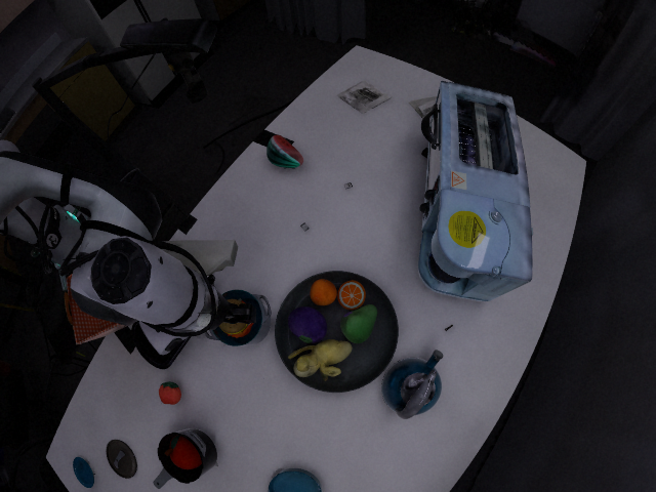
Input: How far apart, point to point, are the watermelon slice seen at (283, 148) and the black pot seen at (208, 456)?
Output: ~28.9 in
Input: Given 53 in, is the watermelon slice seen at (283, 148) nearer the camera than that? (yes/no)
Output: yes
Input: The blue kettle seen at (417, 406) — depth?
Output: ~17.7 in
Input: nearer the camera? the orange toy fruit seen at (318, 295) or the light blue toaster oven seen at (478, 262)
Output: the light blue toaster oven
